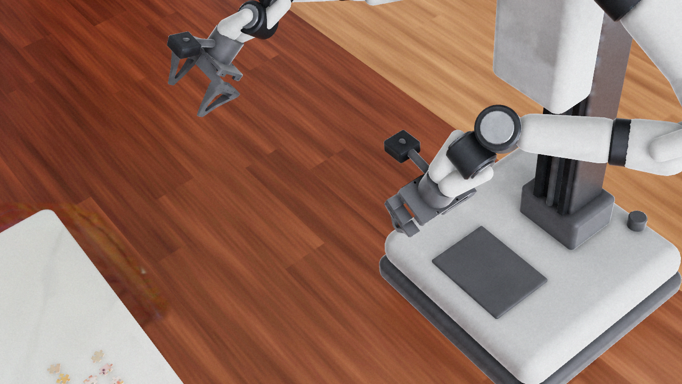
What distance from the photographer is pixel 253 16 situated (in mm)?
1468

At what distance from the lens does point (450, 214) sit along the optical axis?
1.972 m

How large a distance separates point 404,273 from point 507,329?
0.937 ft

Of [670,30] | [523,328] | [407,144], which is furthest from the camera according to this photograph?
[523,328]

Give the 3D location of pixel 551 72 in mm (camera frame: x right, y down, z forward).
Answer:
(346, -197, 1437)

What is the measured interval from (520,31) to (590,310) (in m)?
0.633

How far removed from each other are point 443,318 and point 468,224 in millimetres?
216

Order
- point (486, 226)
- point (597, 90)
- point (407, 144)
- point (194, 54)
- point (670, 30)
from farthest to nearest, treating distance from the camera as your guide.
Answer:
point (486, 226), point (597, 90), point (194, 54), point (407, 144), point (670, 30)

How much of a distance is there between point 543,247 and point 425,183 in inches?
26.96

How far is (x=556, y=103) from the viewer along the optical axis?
1474 millimetres

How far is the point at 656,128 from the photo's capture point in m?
1.134

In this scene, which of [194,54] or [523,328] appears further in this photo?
[523,328]

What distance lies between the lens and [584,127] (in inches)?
45.69

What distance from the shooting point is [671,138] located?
110.6 centimetres

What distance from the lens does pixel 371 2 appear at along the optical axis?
1.602m

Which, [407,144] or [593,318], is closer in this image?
[407,144]

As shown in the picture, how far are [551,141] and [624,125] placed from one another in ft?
0.315

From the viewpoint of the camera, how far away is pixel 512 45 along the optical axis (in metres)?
1.484

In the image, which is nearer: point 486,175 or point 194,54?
point 486,175

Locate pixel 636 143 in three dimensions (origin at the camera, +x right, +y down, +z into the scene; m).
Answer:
(0.384, -0.063, 1.134)

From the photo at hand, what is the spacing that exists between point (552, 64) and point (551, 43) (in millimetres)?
40

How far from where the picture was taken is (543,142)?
1.179 metres

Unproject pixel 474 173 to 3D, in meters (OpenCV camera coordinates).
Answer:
(0.189, -0.026, 1.237)
